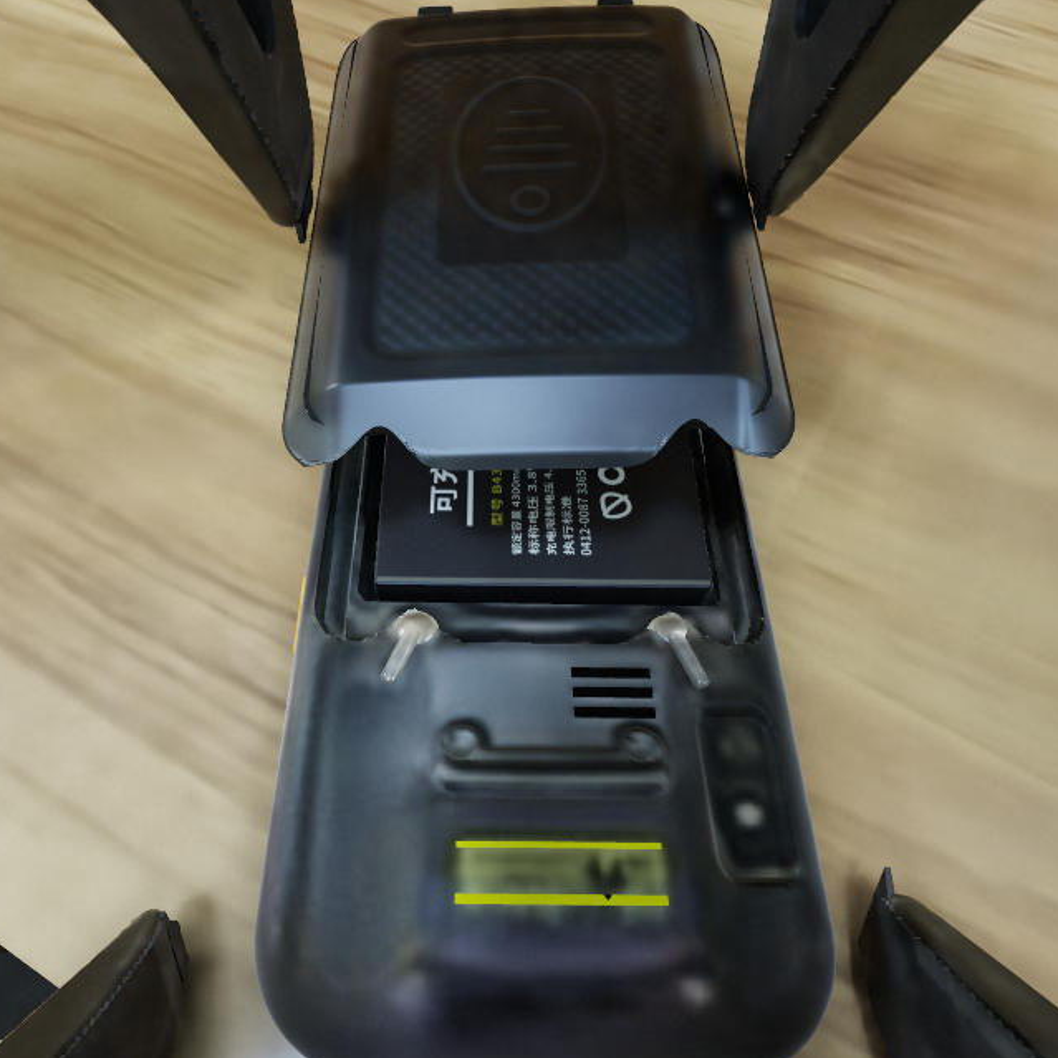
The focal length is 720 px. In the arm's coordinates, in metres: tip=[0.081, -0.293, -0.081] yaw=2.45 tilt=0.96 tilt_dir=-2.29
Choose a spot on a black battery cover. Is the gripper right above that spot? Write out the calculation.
Black battery cover: at (588, 171)
Where the gripper would land: (521, 933)
Error right in the image ≈ 0.008 m
Error up in the image ≈ 0.091 m
Image right, in the arm's axes = (cos(yaw), sin(yaw)) = (cos(2.45), sin(2.45)) = (-0.770, 0.638)
Image up, in the arm's axes = (-sin(yaw), cos(yaw)) = (-0.638, -0.770)
Move = error right * image right + error up * image up = 0.008 * (-0.770, 0.638) + 0.091 * (-0.638, -0.770) = (-0.064, -0.065) m
New position = tip + move = (0.081, -0.293) + (-0.064, -0.065) = (0.017, -0.358) m
Length of the move = sqrt((-0.064)^2 + (-0.065)^2) = 0.091 m
Lined up (within 0.02 m)? 0.091 >= 0.02, so no
